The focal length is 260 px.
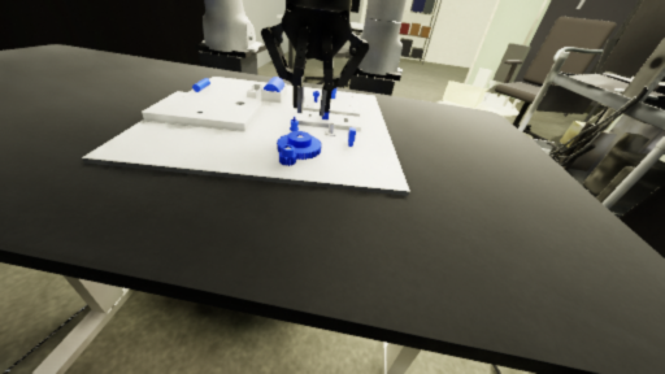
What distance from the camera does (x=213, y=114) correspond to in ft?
1.302

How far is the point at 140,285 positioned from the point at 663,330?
0.420m

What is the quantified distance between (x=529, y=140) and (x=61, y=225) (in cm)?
70.2

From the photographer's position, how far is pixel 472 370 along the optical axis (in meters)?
0.904

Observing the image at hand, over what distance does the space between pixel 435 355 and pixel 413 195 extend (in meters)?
0.899

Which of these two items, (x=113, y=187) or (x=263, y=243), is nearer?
(x=263, y=243)

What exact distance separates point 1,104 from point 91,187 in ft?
1.016

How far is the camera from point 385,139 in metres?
0.425

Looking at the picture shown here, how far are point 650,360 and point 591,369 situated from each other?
0.053 metres

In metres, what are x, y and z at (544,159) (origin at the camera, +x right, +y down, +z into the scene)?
(0.371, -0.049, 0.450)

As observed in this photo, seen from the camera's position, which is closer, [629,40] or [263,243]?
[263,243]

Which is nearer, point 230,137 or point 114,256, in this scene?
point 114,256

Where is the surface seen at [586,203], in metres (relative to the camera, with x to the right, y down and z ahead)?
(0.344, 0.022, 0.349)

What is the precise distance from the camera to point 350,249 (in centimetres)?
23.8

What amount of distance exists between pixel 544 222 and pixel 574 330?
0.141 metres

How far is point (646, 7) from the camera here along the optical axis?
0.918 m

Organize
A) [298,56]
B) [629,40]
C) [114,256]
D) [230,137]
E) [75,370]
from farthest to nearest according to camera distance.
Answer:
[629,40] → [75,370] → [230,137] → [298,56] → [114,256]

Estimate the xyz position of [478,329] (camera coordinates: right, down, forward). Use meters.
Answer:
(0.108, 0.106, 0.191)

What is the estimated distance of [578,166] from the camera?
48.98 inches

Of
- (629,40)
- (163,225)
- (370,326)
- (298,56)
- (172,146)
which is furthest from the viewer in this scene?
(629,40)

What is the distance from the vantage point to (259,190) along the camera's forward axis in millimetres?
294

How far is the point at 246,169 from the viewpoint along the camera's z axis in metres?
0.312

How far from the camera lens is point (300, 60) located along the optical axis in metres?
0.318
